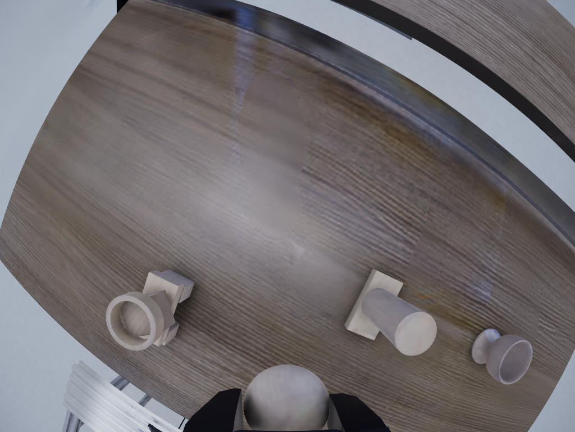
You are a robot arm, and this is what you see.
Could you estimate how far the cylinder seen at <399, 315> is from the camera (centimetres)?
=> 17.4
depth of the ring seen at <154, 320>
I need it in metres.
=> 0.180
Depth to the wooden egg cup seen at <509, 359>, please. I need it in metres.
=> 0.230
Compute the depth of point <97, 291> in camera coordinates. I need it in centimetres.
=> 27.2
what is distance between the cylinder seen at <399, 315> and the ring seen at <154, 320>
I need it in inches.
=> 6.3
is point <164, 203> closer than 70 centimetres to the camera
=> Yes
